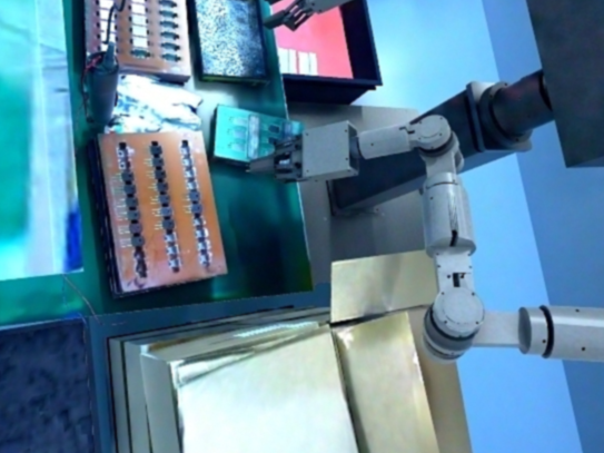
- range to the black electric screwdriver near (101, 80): 705 mm.
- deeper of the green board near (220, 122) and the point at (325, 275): The point at (325, 275).
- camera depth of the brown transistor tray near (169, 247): 894 mm.
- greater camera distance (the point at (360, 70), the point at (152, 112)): The point at (360, 70).
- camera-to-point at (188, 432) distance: 685 mm.
